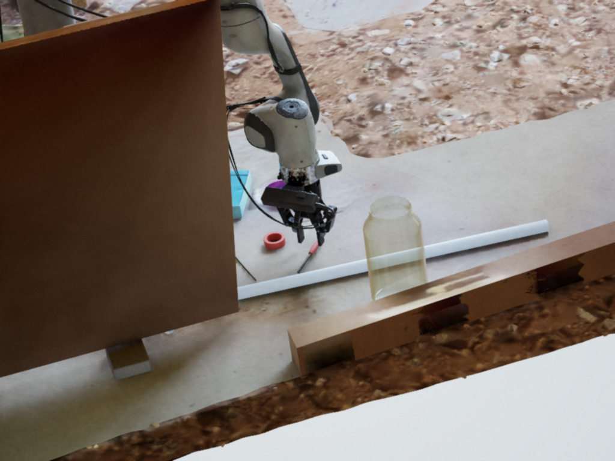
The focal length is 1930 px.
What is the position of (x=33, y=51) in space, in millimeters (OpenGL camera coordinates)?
(-481, 315, -3384)

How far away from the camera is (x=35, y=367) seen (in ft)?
13.198

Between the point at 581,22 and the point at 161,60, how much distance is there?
71.64 inches

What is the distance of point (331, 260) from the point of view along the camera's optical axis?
4274 millimetres

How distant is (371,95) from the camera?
15.881 ft

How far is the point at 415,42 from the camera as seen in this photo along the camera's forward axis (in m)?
5.037

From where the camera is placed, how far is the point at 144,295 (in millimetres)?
3973

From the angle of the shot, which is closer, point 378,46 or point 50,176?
point 50,176

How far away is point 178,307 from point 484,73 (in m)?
1.227

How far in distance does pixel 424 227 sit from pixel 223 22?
0.681 m

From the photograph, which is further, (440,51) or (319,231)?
(440,51)

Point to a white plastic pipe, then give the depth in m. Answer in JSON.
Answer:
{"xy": [296, 280], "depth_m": 4.189}

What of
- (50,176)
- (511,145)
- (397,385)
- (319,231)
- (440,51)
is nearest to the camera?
(50,176)

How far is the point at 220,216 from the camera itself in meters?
3.871

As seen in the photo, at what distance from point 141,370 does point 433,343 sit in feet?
2.003

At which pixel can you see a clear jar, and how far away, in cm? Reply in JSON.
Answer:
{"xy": [381, 233], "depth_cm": 397.5}

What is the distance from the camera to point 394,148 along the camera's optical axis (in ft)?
15.190

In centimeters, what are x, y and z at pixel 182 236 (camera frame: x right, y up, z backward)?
(-25.1, -1.3, -387.9)

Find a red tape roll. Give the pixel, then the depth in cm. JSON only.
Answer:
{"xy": [280, 242], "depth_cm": 432.9}

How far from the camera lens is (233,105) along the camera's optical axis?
4.236 metres
